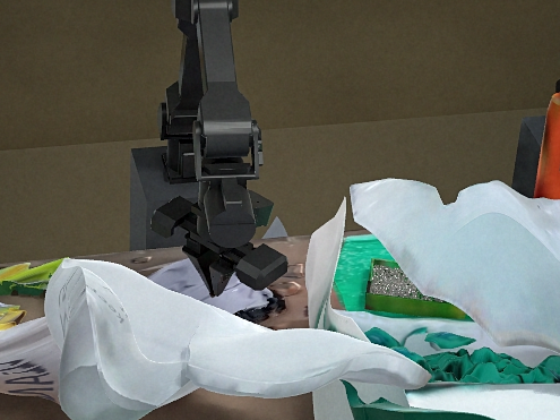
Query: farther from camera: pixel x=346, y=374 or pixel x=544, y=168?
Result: pixel x=544, y=168
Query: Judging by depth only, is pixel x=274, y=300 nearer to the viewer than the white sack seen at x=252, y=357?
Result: nope
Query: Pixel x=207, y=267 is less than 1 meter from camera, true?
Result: nope
